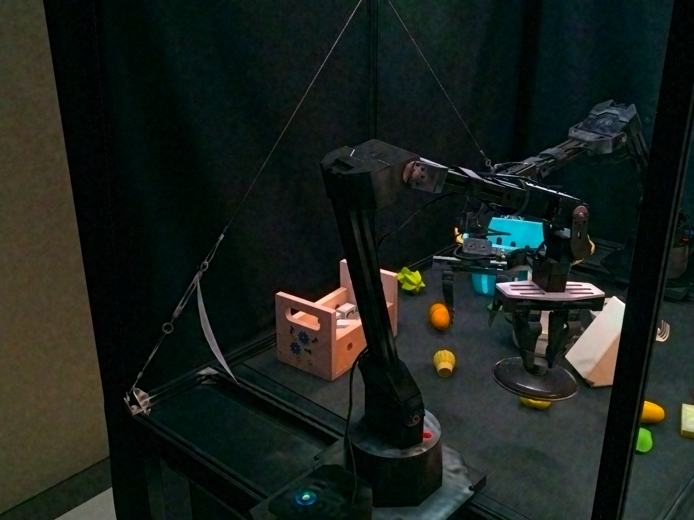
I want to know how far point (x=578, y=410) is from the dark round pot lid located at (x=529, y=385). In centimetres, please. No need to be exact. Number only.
21

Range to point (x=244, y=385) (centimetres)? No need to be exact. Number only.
118

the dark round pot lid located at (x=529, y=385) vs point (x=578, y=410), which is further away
point (x=578, y=410)

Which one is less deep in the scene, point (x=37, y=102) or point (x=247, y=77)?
point (x=247, y=77)

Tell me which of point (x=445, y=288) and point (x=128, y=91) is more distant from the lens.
point (x=445, y=288)

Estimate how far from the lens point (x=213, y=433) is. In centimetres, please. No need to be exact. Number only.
110

